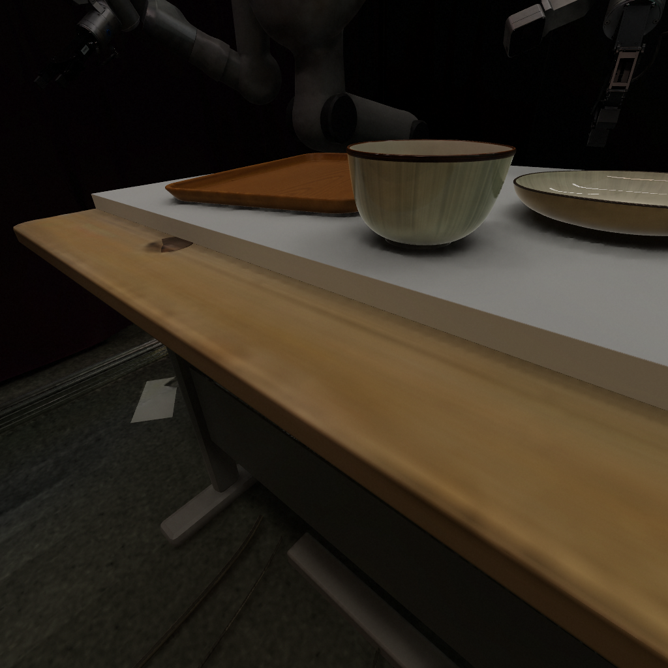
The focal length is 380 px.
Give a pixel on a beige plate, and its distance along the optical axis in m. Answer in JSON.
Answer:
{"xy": [636, 210], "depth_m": 0.245}

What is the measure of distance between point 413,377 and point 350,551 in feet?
1.463

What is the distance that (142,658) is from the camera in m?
0.603

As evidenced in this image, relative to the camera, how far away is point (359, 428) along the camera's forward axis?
0.507ft

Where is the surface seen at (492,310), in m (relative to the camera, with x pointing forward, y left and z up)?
(0.195, -0.081, 0.012)

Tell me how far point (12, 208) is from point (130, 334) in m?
0.543

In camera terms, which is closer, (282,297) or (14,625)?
(282,297)

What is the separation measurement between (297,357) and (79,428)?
1.139m

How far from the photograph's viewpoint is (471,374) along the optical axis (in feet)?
0.597

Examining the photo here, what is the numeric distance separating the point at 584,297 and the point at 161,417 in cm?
111.0

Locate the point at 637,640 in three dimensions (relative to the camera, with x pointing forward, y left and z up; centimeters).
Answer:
(9.3, -7.4, -7.5)

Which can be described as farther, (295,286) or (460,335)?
(295,286)

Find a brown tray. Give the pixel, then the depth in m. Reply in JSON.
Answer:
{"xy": [327, 180], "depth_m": 0.527}

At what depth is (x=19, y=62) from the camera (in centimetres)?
109.4

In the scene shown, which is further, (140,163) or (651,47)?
(140,163)

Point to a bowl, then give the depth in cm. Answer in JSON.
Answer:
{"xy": [387, 198], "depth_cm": 24.3}

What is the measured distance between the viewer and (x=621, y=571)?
0.344 feet

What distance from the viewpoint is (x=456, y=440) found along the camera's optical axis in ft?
0.483

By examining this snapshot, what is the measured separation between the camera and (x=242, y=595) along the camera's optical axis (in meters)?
0.683

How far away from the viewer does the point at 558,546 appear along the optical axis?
0.365 feet
